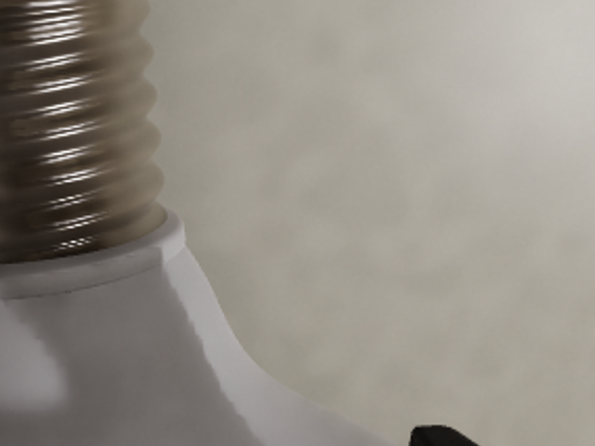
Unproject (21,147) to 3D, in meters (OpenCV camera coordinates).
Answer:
(-0.021, -0.006, 0.106)

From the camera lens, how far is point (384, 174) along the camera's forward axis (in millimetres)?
175

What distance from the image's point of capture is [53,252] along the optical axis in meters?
0.109

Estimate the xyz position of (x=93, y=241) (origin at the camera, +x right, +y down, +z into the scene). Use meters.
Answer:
(-0.016, 0.001, 0.111)

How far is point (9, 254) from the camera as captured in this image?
0.355ft

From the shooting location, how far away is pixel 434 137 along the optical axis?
175mm

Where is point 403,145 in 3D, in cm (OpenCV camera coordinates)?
(1.3, -0.9, 17.4)

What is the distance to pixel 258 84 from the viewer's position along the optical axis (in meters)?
0.164

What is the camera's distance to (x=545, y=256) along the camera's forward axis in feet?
0.619

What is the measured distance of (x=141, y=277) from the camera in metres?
0.112

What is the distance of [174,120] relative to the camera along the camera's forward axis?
162 millimetres

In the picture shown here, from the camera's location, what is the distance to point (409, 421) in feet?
0.631
